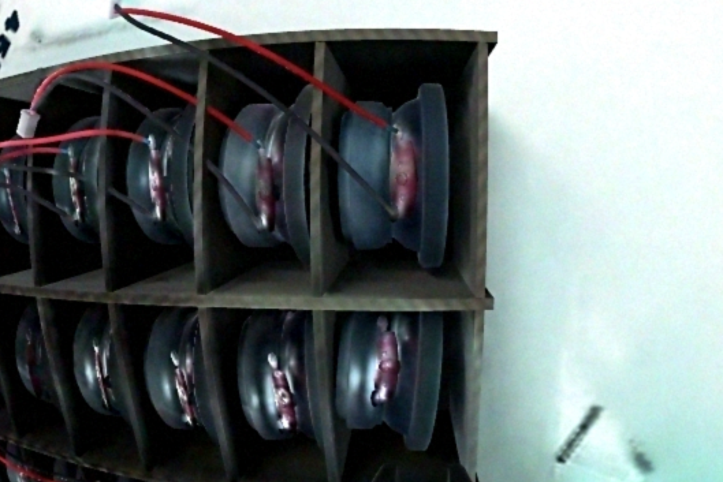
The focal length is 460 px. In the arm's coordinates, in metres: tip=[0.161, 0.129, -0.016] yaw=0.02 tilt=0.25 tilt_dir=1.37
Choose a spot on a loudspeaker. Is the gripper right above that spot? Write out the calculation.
Loudspeaker: at (382, 191)
Spot straight below the gripper: (419, 431)
Error right in the image ≈ -0.010 m
Error up in the image ≈ 0.065 m
Image right, in the arm's axes = (cos(yaw), sin(yaw)) = (cos(0.02), sin(0.02)) = (1.000, 0.020)
Image up, in the arm's axes = (-sin(yaw), cos(yaw)) = (-0.020, 1.000)
Move = error right × image right + error up × image up = -0.010 × (1.000, 0.020) + 0.065 × (-0.020, 1.000) = (-0.011, 0.065) m
Target = tip + move = (0.161, 0.129) + (-0.011, 0.065) = (0.150, 0.194) m
Distance to move = √((-0.011)² + 0.065²) = 0.066 m
Lined up (within 0.02 m)? 0.066 ≥ 0.02, so no
